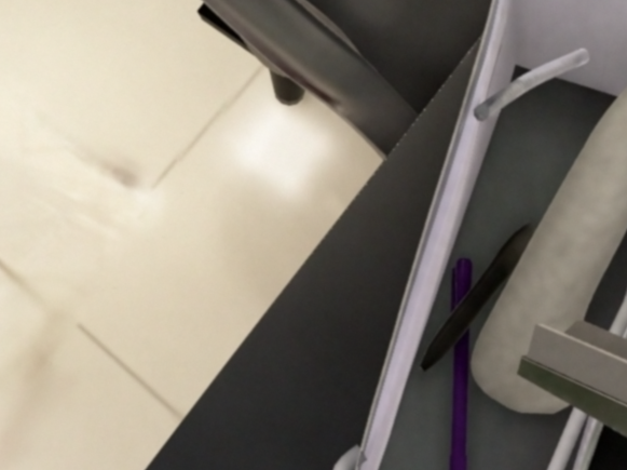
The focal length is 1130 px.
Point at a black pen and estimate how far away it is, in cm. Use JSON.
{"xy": [506, 255], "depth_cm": 58.0}
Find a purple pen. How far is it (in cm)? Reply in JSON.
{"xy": [462, 358], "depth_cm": 57.2}
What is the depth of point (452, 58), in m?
0.930
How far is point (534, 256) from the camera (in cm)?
53.4
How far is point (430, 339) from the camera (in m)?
0.584
